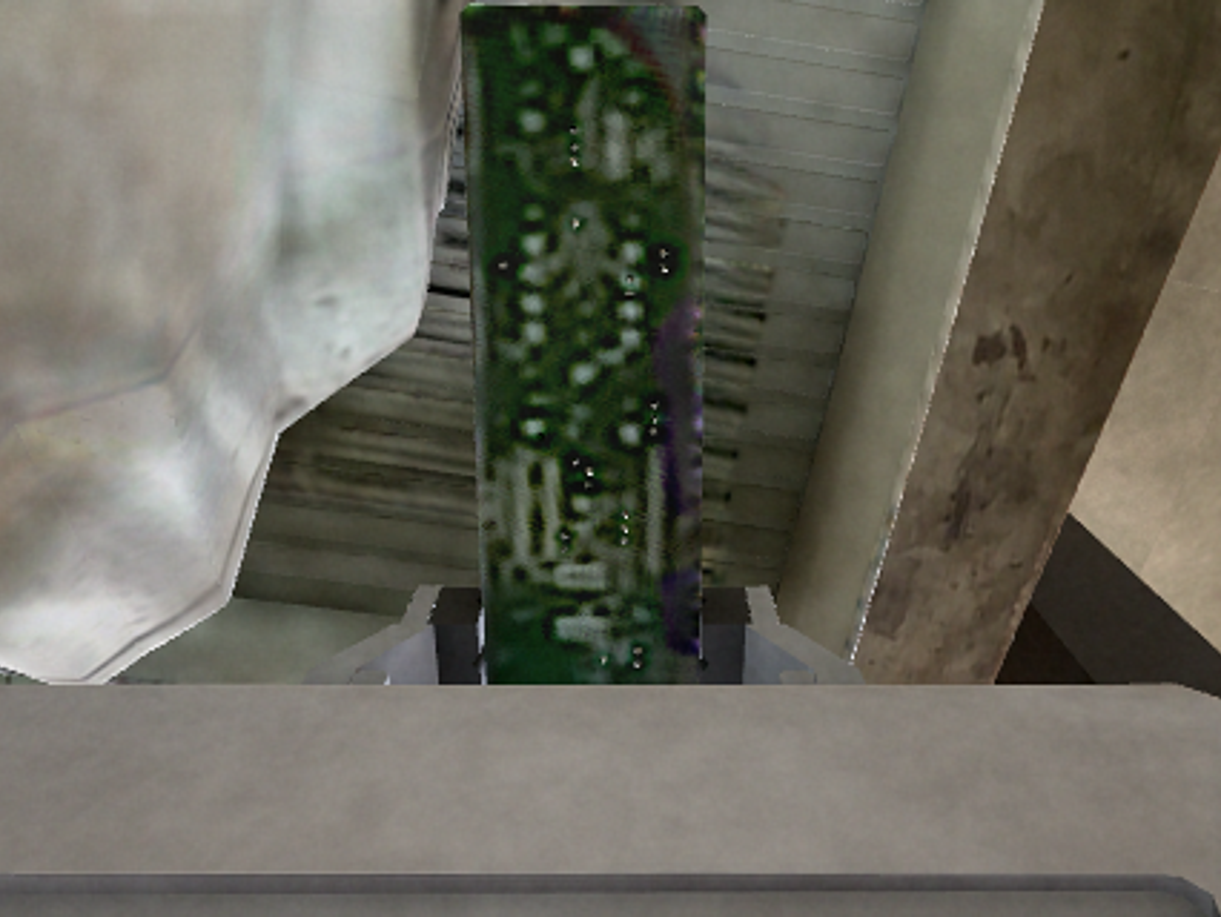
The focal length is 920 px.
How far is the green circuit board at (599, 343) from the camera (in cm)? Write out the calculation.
Physical size ≈ 4.2 cm
Endpoints: (472, 343), (701, 343)
Apparent size = 701 - 472 = 229 px
Distance = focal length * physical size / apparent size = 920 * 4.2 / 229 = 16.9 cm
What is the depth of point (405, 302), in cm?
20.6
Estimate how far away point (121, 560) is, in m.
0.168
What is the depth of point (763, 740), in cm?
12.4
